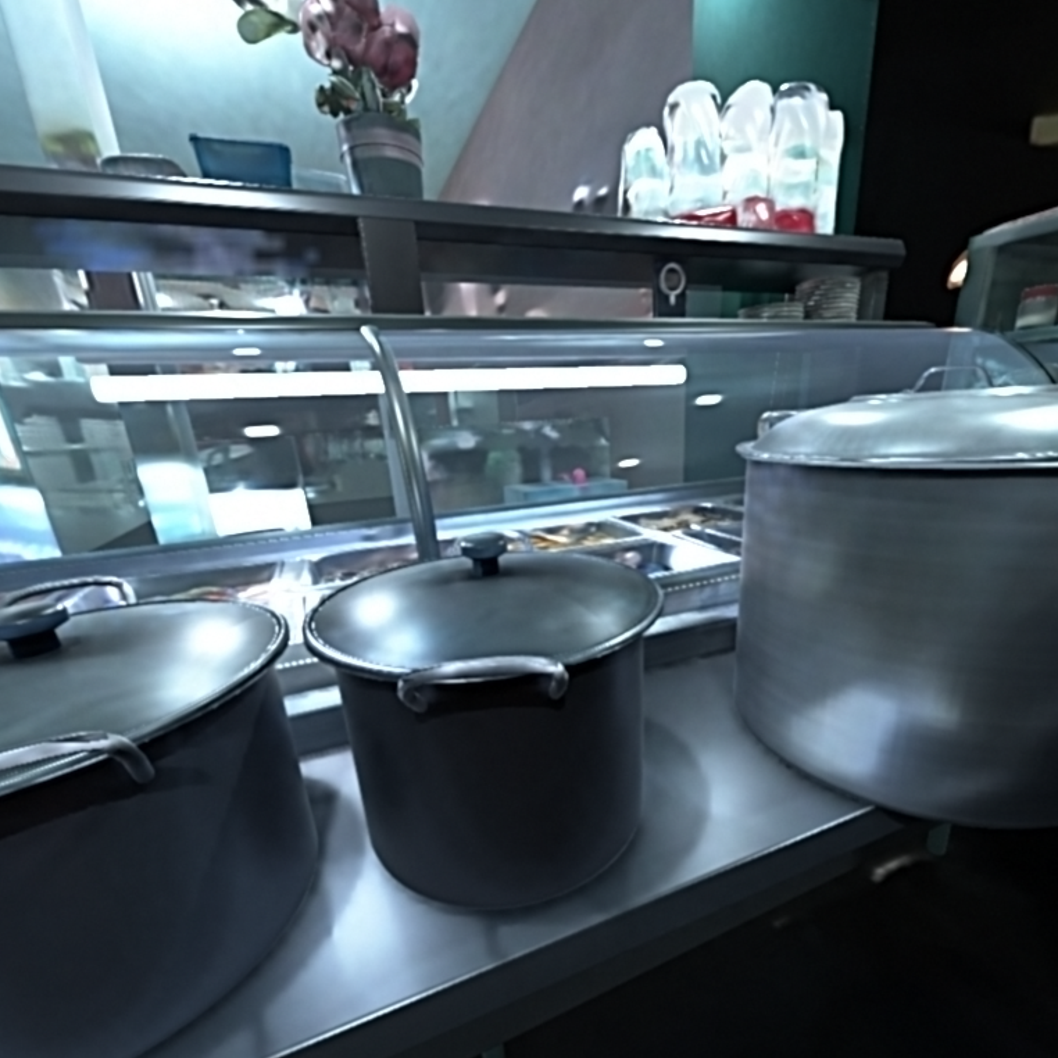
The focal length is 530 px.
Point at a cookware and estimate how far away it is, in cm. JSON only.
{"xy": [583, 621], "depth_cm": 35.5}
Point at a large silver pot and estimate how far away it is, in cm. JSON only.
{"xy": [986, 649], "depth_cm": 38.5}
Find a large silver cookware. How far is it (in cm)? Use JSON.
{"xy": [903, 421], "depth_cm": 40.8}
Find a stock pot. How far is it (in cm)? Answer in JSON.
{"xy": [111, 897], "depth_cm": 27.6}
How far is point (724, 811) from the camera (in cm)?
47.0
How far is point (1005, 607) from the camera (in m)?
0.37
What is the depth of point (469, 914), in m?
0.39
